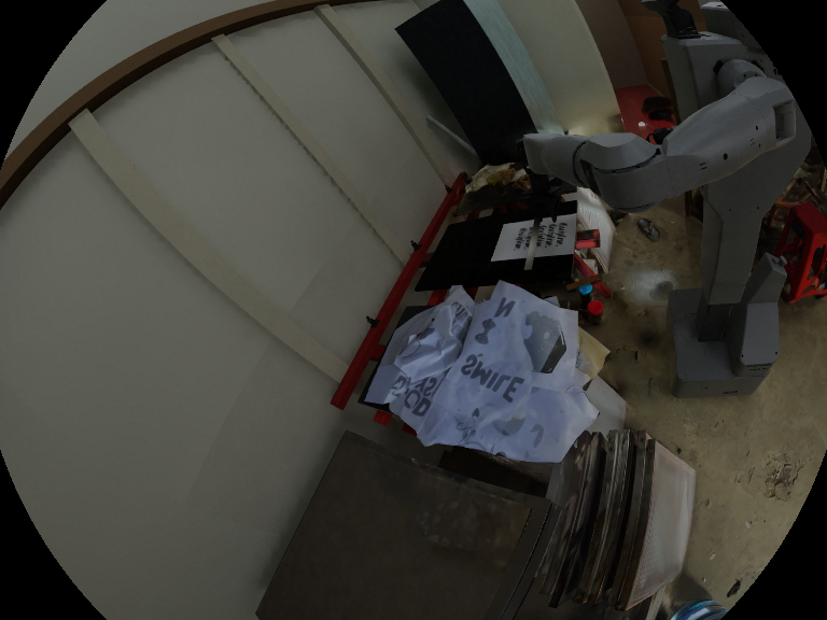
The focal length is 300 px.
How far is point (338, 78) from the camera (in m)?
1.073
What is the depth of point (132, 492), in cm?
48.7
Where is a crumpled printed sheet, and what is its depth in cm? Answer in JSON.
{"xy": [425, 346], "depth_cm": 86.8}
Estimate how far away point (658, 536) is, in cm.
45.3
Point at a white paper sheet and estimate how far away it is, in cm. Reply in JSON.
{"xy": [559, 238], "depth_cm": 89.2}
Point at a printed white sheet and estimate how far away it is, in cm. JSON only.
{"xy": [524, 421], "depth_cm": 59.1}
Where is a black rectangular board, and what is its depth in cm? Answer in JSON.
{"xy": [489, 194], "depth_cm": 133.8}
